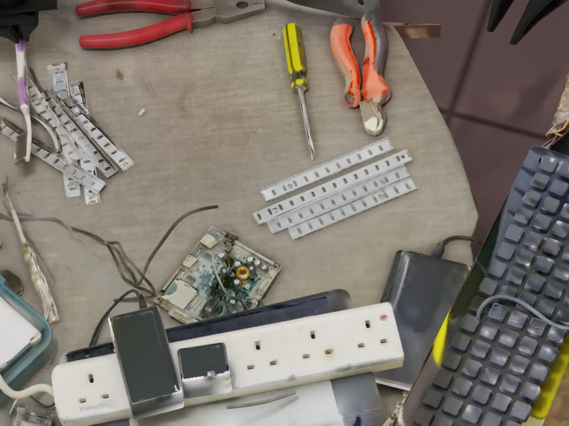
<question>So how far away from us is the yellow black screwdriver near (x=289, y=31) in this picture? Report lengths in feet. Roughly is fine.</question>
<answer>7 ft</answer>
<question>In the actual world, pixel (x=486, y=31) is how far from the plug adapter near (x=214, y=376)? Report lengths in feet. Roughly is fine.</question>
<answer>5 ft</answer>
<question>In this picture, how far from the camera is the off-white elongated strip near (x=38, y=276)? Report lengths in feet. Roughly is fine.</question>
<answer>6 ft</answer>
<question>Estimate depth: the plug adapter near (x=214, y=376). Report lengths in feet. Roughly is fine.</question>
<answer>6 ft</answer>
<question>the depth at the orange handled side cutters near (x=375, y=44)? Report lengths in feet. Roughly is fine.</question>
<answer>7 ft</answer>
<question>Which sits closer to the camera, pixel (x=486, y=31) or pixel (x=194, y=268), in this frame?</question>
<answer>pixel (x=194, y=268)</answer>
